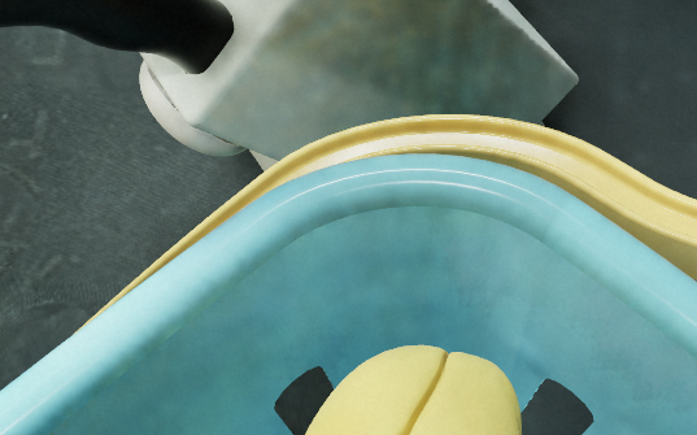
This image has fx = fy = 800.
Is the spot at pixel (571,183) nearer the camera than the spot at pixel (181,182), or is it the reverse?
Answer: the spot at pixel (571,183)
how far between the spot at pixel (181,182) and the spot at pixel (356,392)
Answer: approx. 205 mm
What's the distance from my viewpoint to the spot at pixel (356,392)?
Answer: approx. 105 mm
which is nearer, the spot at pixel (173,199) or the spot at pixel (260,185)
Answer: the spot at pixel (260,185)
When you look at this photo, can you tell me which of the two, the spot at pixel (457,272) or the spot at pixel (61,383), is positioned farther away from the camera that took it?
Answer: the spot at pixel (457,272)
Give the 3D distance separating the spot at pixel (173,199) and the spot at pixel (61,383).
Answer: approx. 170 mm
